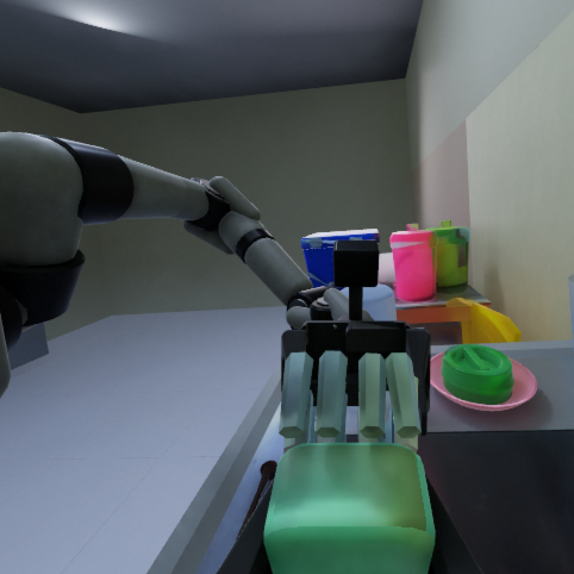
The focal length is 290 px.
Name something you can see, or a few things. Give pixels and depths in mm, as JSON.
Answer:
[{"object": "green lid", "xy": [466, 365], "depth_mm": 534}, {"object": "green scrub brush", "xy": [334, 521], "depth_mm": 76}]

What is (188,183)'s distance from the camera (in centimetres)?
48.3

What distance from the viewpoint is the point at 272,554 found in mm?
84

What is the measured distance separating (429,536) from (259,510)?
4.6cm

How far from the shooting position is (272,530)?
0.267 feet

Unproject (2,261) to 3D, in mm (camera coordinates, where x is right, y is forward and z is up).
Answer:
(-229, 325, 33)

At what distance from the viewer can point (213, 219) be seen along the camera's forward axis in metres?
0.54

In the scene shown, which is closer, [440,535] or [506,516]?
[440,535]

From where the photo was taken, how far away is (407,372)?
0.295 feet

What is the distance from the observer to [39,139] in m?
0.30

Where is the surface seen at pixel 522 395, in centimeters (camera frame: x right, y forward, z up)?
(42.9, 46.7, -19.0)

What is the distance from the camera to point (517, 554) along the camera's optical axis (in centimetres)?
47.3

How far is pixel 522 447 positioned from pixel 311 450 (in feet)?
1.80

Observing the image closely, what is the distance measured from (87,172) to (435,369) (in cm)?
63.8

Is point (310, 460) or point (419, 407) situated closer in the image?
point (310, 460)

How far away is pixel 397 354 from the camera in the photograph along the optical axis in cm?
9.5

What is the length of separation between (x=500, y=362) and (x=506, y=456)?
5.67 inches
